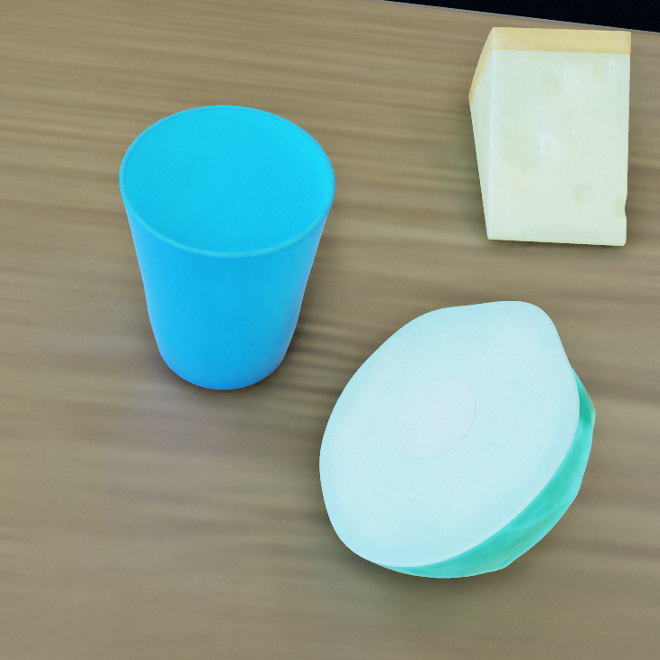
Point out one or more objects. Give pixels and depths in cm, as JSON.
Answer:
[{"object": "blue plastic cup", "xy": [226, 274], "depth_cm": 23.7}, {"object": "halved toy vegetable", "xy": [418, 418], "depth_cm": 23.9}, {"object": "cheese wedge", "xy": [538, 165], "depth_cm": 31.7}]

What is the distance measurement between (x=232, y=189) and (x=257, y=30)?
0.106m

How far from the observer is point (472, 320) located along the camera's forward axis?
0.246m

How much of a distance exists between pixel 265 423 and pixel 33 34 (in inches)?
5.89

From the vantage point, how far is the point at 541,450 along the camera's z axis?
0.218 m

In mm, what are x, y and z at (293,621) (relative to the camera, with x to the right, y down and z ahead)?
(-7, 58, 244)

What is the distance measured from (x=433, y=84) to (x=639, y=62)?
0.066 m

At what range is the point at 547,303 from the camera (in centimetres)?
30.4

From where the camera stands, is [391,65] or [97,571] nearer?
[97,571]

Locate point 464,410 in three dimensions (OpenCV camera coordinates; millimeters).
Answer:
(26, 15, 234)

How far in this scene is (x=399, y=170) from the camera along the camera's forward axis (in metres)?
0.329

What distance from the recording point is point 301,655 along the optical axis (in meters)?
0.240

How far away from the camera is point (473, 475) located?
8.82 inches

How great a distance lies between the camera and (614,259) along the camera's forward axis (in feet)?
1.034

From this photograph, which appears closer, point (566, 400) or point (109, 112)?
point (566, 400)

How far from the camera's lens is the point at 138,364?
11.04 inches

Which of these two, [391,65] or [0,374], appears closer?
[0,374]

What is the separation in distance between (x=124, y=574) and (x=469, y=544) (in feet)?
0.244
